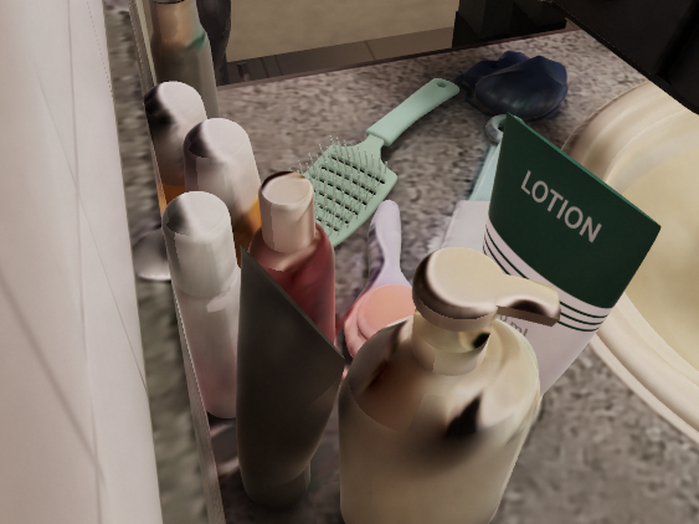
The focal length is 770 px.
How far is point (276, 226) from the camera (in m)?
0.411
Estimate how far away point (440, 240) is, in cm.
57.5
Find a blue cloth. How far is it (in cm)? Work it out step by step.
Position in the image: (523, 78)
Edge pixels: (464, 75), (567, 93)
Apparent size = √((567 - 464)² + (93 - 75)²) = 105 px
True size ≈ 9.3 cm
Distance = focal length × true size / apparent size = 770 × 9.3 / 105 = 68.2 cm
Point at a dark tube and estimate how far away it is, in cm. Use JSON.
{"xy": [277, 356], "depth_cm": 34.8}
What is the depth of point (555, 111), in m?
0.679
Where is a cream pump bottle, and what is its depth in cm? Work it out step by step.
Position in the image: (447, 476)
Edge pixels: (339, 435), (526, 435)
Apparent size = 526 - 339 = 187 px
True size ≈ 8.4 cm
Distance = focal length × true size / apparent size = 770 × 8.4 / 187 = 34.6 cm
